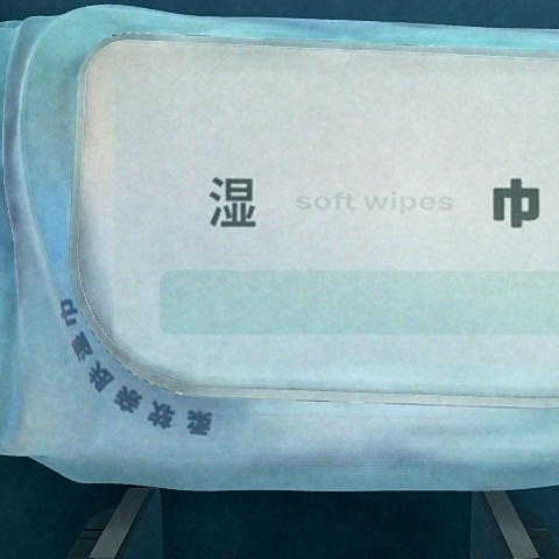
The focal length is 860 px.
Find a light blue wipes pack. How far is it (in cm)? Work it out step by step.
Pixel: (508, 341)
Opposite edges: (322, 491), (349, 19)
Span in the image = √((349 - 322)² + (491 - 19)²) = 473 px
Actual span ≈ 9.6 cm
Depth = focal length · actual span / span in the image = 860 · 9.6 / 473 = 17.5 cm
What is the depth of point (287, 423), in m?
0.17
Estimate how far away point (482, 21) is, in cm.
24.5
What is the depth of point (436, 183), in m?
0.16
